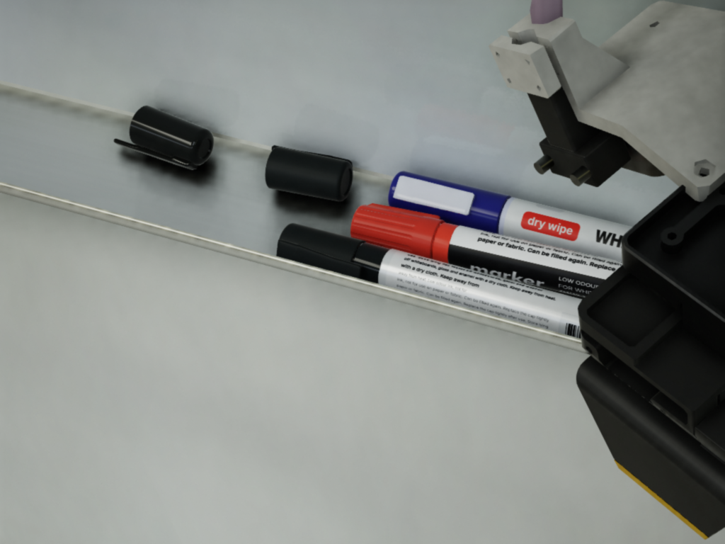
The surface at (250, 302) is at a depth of 0.770 m.
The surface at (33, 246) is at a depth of 0.817 m.
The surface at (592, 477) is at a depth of 0.749 m.
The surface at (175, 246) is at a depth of 0.764 m.
